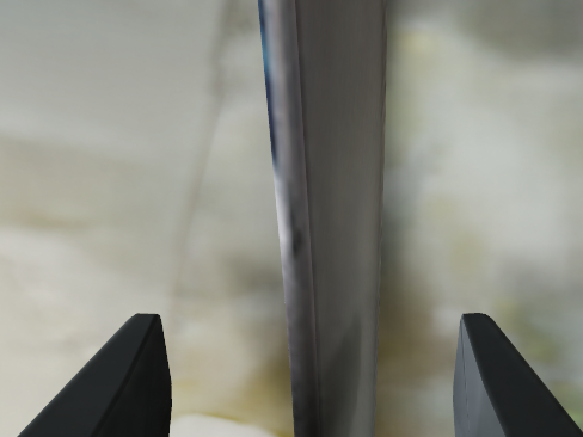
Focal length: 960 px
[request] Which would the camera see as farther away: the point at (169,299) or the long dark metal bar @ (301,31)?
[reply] point at (169,299)
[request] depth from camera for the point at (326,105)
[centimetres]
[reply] 9
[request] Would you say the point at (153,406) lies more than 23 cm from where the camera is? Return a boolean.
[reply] false
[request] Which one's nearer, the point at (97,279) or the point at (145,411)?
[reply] point at (145,411)
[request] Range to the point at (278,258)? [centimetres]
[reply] 13
